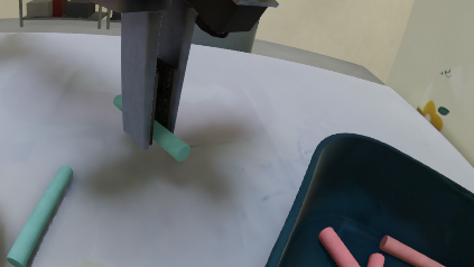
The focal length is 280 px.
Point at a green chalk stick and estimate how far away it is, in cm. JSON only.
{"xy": [178, 149], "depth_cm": 15.7}
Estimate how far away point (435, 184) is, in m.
0.14
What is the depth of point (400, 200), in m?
0.15
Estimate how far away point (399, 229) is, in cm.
15.6
